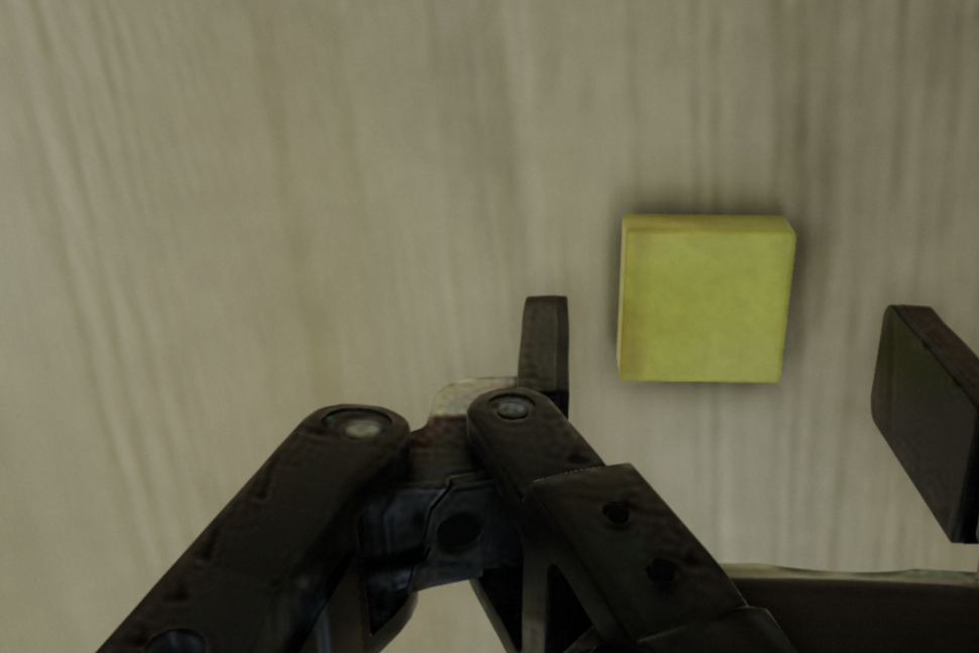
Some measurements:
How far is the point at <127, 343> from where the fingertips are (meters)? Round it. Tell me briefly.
It measures 0.12 m.
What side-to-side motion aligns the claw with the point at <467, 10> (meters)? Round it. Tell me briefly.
0.04 m to the left, approximately.
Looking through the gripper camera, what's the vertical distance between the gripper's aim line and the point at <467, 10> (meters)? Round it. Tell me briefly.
You need 0.05 m up.
